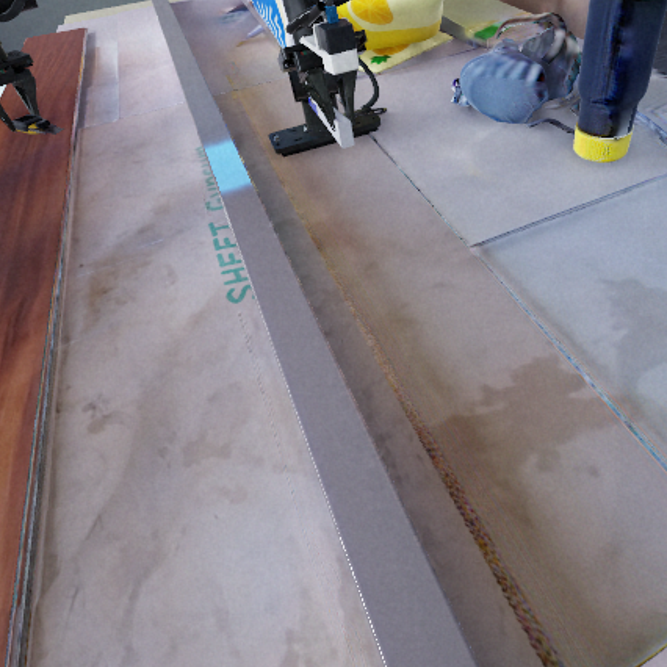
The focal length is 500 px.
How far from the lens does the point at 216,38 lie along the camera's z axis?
1363 millimetres

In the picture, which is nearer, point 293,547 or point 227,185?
point 293,547

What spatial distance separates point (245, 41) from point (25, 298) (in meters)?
0.99

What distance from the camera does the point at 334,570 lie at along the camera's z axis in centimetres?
42.9

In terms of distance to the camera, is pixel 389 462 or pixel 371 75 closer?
pixel 389 462

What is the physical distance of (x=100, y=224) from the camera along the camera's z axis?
80.6cm

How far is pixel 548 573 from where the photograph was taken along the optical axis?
39.3cm

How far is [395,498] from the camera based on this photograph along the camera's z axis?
39.8 centimetres

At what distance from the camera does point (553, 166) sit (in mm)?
703

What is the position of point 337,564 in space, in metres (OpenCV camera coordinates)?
(0.008, 0.171, 0.431)

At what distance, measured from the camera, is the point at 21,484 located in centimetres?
52.3

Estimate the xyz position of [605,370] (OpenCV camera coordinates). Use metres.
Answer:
(0.274, 0.033, 0.487)

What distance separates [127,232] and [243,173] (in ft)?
0.64

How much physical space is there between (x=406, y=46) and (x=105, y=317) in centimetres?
84.8

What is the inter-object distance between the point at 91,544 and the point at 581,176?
71.8 centimetres

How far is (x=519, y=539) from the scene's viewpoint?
1.350 ft

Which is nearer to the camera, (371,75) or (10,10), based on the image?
(10,10)

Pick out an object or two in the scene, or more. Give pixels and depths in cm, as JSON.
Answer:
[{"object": "blue-grey pouch", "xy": [508, 96], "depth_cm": 76.8}, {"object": "long rail", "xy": [415, 622], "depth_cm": 34.9}, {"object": "dark insulated tumbler", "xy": [620, 46], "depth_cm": 54.6}]
